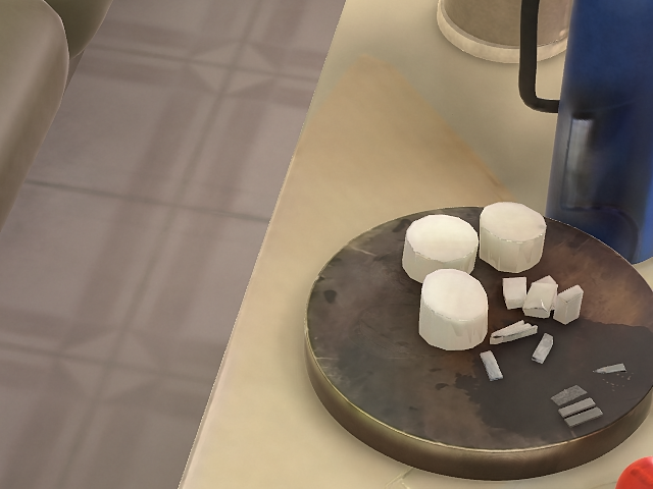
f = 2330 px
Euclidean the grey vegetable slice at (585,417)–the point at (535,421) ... 0.04 meters
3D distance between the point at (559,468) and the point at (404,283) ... 0.24 meters
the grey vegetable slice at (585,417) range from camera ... 1.97 meters
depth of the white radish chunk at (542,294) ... 2.07 meters
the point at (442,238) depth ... 2.09 meters
